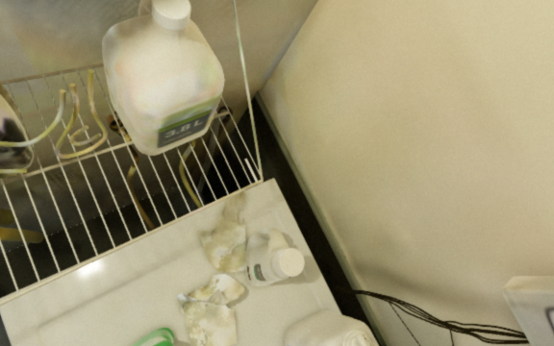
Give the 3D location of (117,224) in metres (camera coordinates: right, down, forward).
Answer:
(-0.840, 0.270, 1.674)

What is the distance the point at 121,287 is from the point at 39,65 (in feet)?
1.596

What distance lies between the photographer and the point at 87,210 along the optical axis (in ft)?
4.777

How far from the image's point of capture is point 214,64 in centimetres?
43.6

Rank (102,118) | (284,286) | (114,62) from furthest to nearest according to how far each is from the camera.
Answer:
1. (284,286)
2. (102,118)
3. (114,62)

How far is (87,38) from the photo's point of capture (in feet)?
1.689

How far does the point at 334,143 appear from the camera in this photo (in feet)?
2.772

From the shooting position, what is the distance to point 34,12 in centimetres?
42.9

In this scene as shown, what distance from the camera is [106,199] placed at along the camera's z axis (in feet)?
4.680

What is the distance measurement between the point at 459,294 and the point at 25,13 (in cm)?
91.2

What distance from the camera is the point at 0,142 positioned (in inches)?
14.76

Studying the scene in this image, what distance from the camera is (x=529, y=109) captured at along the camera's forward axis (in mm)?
450

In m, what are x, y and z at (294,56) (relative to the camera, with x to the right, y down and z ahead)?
(0.049, -0.320, 0.850)

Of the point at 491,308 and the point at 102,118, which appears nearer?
the point at 491,308

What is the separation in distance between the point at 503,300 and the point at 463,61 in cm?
45.1

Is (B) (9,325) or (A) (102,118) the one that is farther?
(A) (102,118)

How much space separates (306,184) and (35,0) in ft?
2.556
